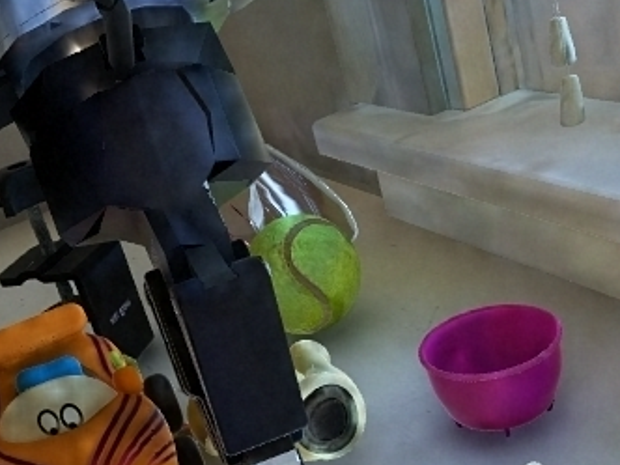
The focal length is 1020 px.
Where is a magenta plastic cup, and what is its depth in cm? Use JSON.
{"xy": [510, 365], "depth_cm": 45.5}
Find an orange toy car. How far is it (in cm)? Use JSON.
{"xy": [98, 450], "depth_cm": 39.4}
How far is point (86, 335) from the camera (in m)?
0.46
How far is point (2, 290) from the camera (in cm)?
75.0
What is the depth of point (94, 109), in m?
0.32
